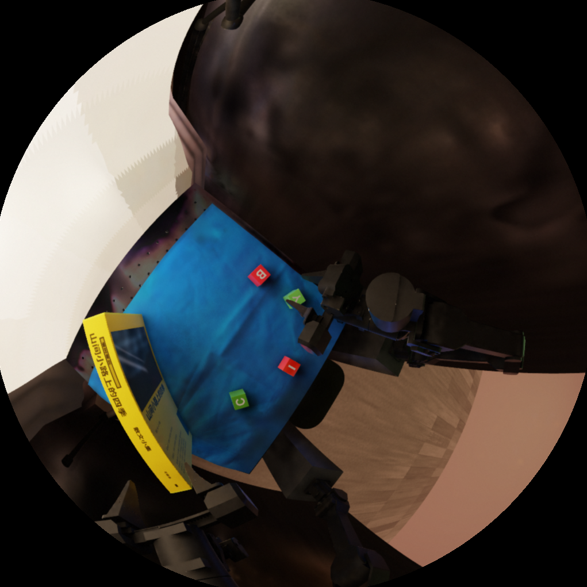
- Which one is deeper in the image, the yellow box at 158,435 or the spot at 133,318? Tell me briefly.
- The spot at 133,318.
- Which one is deeper in the image, the spot at 352,277 or the spot at 234,440? Tell me briefly.
- The spot at 234,440.
- Which one is deeper in the image, the spot at 309,311 or the spot at 455,355? Tell me briefly.
- The spot at 455,355.
